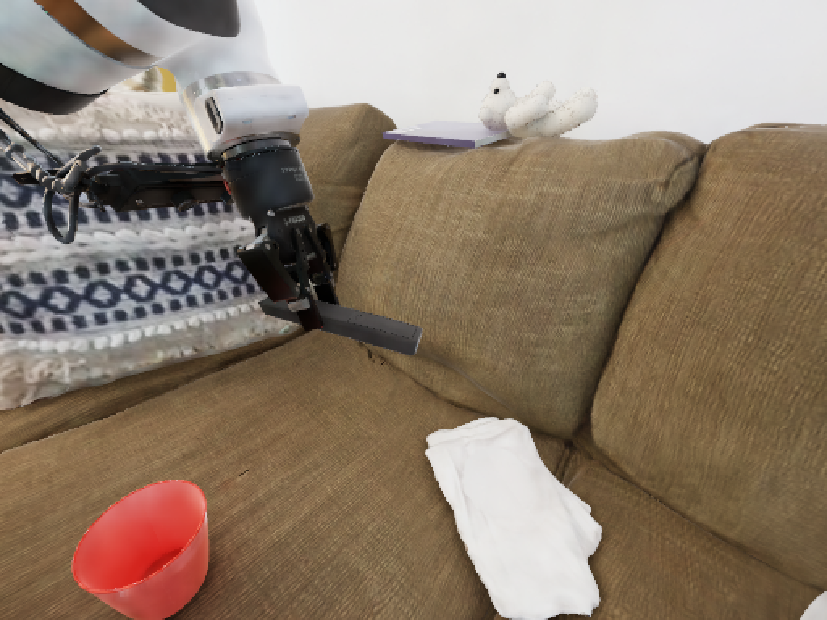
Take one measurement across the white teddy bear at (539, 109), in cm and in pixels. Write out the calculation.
Actual size ≈ 17.3 cm
Opposite edges: (483, 99), (589, 119)
Size in pixels = √((589 - 483)² + (119 - 99)²) = 108 px
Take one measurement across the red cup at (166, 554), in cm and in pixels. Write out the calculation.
Actual size ≈ 9.7 cm
Opposite edges: (103, 513), (204, 579)
Size in pixels = √((204 - 103)² + (579 - 513)²) = 121 px
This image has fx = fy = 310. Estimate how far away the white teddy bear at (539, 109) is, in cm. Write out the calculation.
Distance from the camera = focal length × actual size / size in pixels = 310 × 17.3 / 108 = 49.7 cm
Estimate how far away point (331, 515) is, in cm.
33.8
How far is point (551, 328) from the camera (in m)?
0.424
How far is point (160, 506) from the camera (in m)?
0.273
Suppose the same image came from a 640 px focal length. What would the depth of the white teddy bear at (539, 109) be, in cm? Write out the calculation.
Distance from the camera = focal length × actual size / size in pixels = 640 × 17.3 / 108 = 102.5 cm
